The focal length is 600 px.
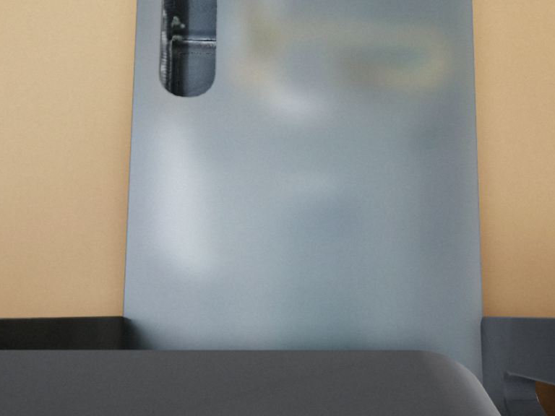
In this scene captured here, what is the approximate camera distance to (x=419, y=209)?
124mm

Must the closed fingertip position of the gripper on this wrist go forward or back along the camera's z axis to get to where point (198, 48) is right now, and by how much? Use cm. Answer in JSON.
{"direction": "forward", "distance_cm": 2.4}

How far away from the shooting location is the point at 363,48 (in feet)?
0.42

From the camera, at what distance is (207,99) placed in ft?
0.42

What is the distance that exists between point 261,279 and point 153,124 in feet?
0.13

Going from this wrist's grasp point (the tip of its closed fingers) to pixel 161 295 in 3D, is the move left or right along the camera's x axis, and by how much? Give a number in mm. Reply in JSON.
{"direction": "left", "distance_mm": 28}

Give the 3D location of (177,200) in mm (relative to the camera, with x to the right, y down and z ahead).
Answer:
(-21, -2, 125)

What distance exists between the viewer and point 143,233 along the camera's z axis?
0.406 feet

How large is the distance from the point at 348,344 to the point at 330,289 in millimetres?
11

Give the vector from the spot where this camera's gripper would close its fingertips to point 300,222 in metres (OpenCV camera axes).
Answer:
(-0.001, -0.026, 0.001)

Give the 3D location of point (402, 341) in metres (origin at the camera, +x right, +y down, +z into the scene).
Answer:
(0.025, 0.027, 0.120)

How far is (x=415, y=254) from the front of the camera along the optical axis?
123 mm

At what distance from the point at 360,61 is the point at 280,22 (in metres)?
0.02

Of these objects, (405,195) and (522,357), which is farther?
(405,195)

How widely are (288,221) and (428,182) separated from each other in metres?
0.03

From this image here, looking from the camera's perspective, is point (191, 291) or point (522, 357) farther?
point (191, 291)

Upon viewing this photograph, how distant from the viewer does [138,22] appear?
0.426ft

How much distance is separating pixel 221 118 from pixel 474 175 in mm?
54

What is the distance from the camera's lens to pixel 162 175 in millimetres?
125

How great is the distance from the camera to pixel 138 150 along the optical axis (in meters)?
0.13

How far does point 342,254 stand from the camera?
12.3cm

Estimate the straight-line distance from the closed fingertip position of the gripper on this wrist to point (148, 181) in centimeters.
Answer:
4.7

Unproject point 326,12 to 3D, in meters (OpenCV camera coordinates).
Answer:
(0.010, -0.042, 0.130)

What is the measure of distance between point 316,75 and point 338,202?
2.8 centimetres

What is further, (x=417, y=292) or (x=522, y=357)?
(x=417, y=292)
